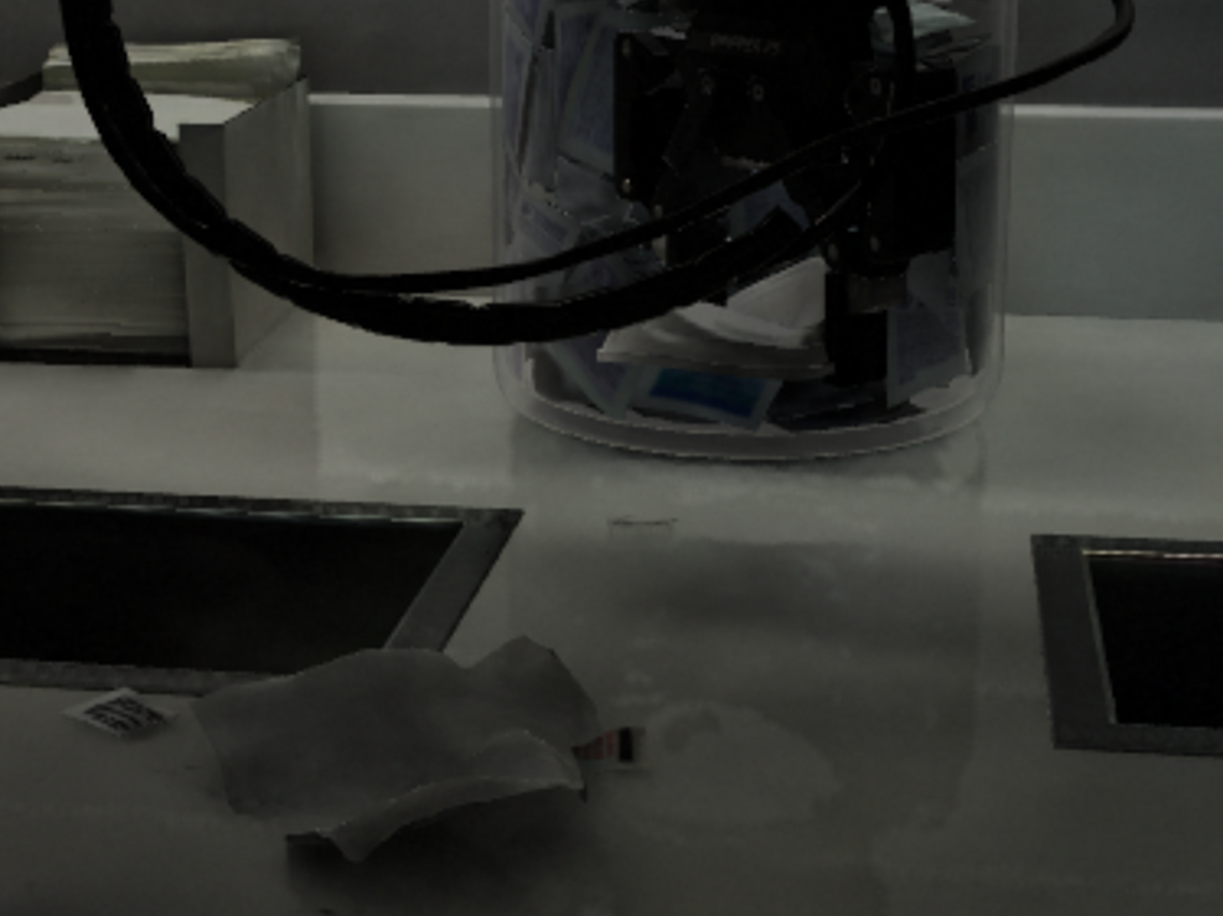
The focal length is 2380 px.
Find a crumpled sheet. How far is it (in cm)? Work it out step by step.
Location: (396, 767)
Edge pixels: (225, 791), (587, 695)
Apparent size = √((587 − 225)² + (791 − 695)²) = 375 px
Actual size ≈ 10.4 cm
Distance = focal length × actual size / apparent size = 2380 × 10.4 / 375 = 66.0 cm
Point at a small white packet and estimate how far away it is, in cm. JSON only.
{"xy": [122, 718], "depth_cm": 67.0}
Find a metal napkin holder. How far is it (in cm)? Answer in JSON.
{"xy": [233, 308], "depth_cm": 106.3}
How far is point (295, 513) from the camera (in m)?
0.86
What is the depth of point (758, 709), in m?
0.68
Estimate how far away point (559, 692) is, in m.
0.66
